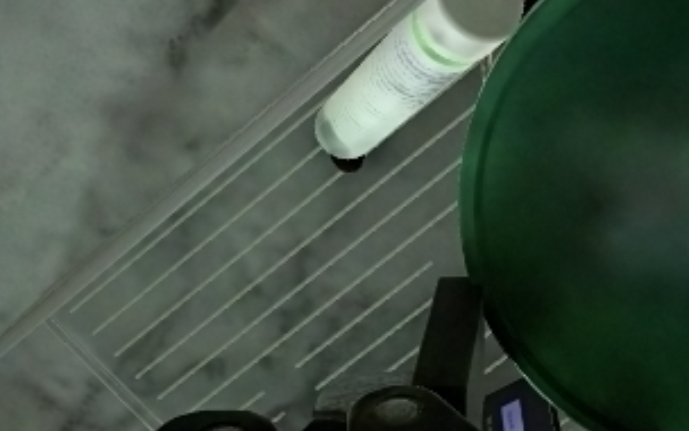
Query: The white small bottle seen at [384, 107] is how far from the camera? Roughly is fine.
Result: about 0.25 m
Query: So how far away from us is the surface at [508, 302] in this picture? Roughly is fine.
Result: about 0.15 m
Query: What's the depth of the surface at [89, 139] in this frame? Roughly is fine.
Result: about 0.32 m
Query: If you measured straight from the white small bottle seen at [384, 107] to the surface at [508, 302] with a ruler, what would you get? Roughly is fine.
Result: about 0.10 m
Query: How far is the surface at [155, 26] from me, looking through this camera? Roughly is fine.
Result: about 0.31 m
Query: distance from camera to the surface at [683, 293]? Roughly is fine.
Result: about 0.15 m
